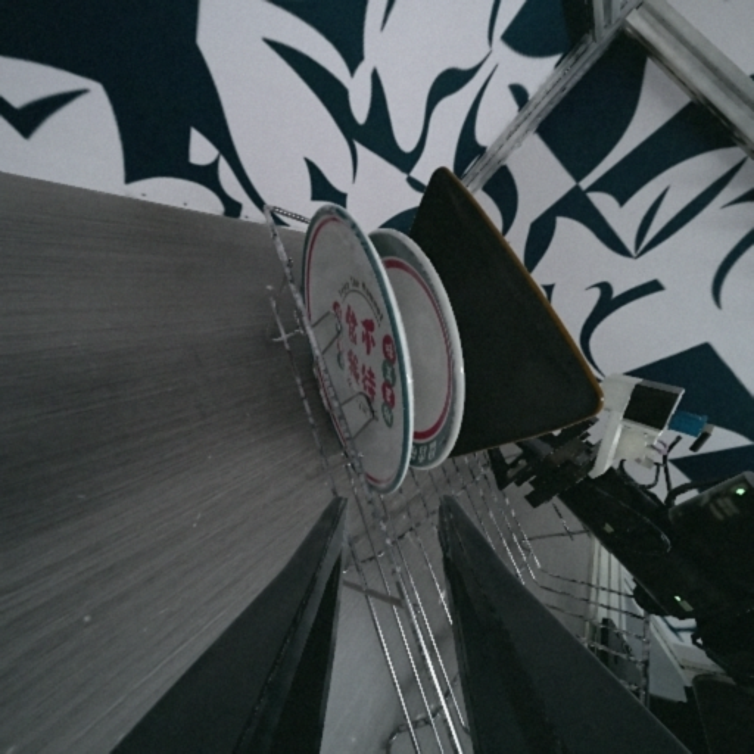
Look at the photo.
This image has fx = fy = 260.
how much further does the gripper need to advance to be level with the metal wire dish rack near (363,588)
A. 5.1 centimeters
B. 1.8 centimeters
C. 3.0 centimeters
=> C.
Find the gripper displacement, left-right and up-down in the camera view, that aligns it with the metal wire dish rack near (363,588).
A. 1.6 centimeters left, 11.1 centimeters down
B. 1.6 centimeters left, 11.1 centimeters up
=> A.
Along the direction of approach, how far does pixel (143,536) lie ahead of the tips?
A. 3.5 centimeters
B. 5.2 centimeters
C. 1.7 centimeters
D. 2.4 centimeters
=> A.
State whether pixel (143,536) appears left or right of the gripper.
A. left
B. right
=> A.
Determine the left-right offset of pixel (0,536) from the fingertips.
A. 19.9 centimeters right
B. 19.9 centimeters left
=> B.
fingertips to pixel (357,660), full move in tool frame pls
A. 2.2 centimeters right, 19.5 centimeters up, 2.4 centimeters forward
B. 2.2 centimeters left, 19.5 centimeters down, 2.4 centimeters forward
C. 2.2 centimeters right, 19.5 centimeters down, 2.4 centimeters forward
D. 2.2 centimeters left, 19.5 centimeters up, 2.4 centimeters forward
=> B.
